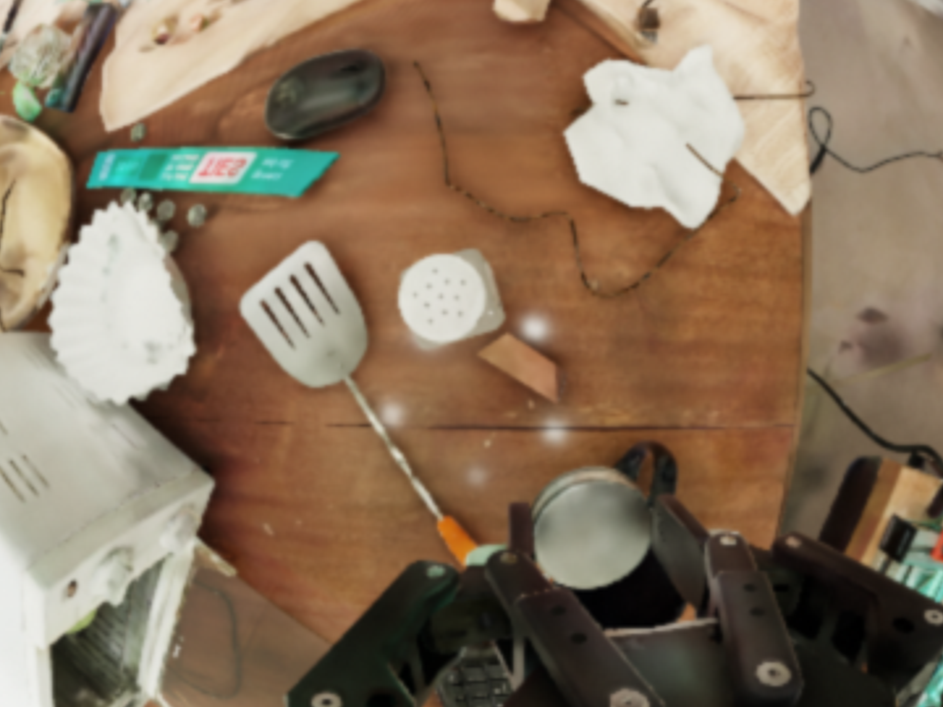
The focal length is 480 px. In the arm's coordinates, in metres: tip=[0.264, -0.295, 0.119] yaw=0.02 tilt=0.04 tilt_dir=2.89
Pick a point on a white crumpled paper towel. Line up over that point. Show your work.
White crumpled paper towel: pixel (658, 111)
Where the gripper would land: (554, 418)
Gap right in the picture ≈ 0.071 m
Gap up in the picture ≈ 0.207 m
Picture right, in the arm's axes = (cos(yaw), sin(yaw)) = (cos(0.02), sin(0.02)) = (1.000, 0.020)
Picture up, in the arm's axes = (-sin(yaw), cos(yaw)) = (-0.020, 1.000)
Move = gap right × picture right + gap up × picture up = 0.071 × (1.000, 0.020) + 0.207 × (-0.020, 1.000) = (0.067, 0.208) m
Target = tip + move = (0.264, -0.295) + (0.067, 0.208) = (0.331, -0.087) m
Distance to move = √(0.067² + 0.208²) = 0.219 m
Lined up already (within 0.02 m)? 0.219 ≥ 0.02, so no
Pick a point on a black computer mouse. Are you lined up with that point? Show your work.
Black computer mouse: pixel (328, 90)
Where the gripper would land: (554, 418)
Gap right in the picture ≈ -0.144 m
Gap up in the picture ≈ 0.228 m
Picture right, in the arm's axes = (cos(yaw), sin(yaw)) = (cos(0.02), sin(0.02)) = (1.000, 0.020)
Picture up, in the arm's axes = (-sin(yaw), cos(yaw)) = (-0.020, 1.000)
Move = gap right × picture right + gap up × picture up = -0.144 × (1.000, 0.020) + 0.228 × (-0.020, 1.000) = (-0.149, 0.225) m
Target = tip + move = (0.264, -0.295) + (-0.149, 0.225) = (0.115, -0.070) m
Distance to move = √((-0.149)² + 0.225²) = 0.270 m
Lined up (within 0.02 m)? 0.270 ≥ 0.02, so no
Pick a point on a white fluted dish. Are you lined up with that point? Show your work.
White fluted dish: pixel (100, 305)
Where the gripper would land: (554, 418)
Gap right in the picture ≈ -0.377 m
Gap up in the picture ≈ 0.102 m
Picture right, in the arm's axes = (cos(yaw), sin(yaw)) = (cos(0.02), sin(0.02)) = (1.000, 0.020)
Picture up, in the arm's axes = (-sin(yaw), cos(yaw)) = (-0.020, 1.000)
Move = gap right × picture right + gap up × picture up = -0.377 × (1.000, 0.020) + 0.102 × (-0.020, 1.000) = (-0.379, 0.094) m
Target = tip + move = (0.264, -0.295) + (-0.379, 0.094) = (-0.115, -0.201) m
Distance to move = √((-0.379)² + 0.094²) = 0.390 m
Lined up (within 0.02 m)? 0.390 ≥ 0.02, so no
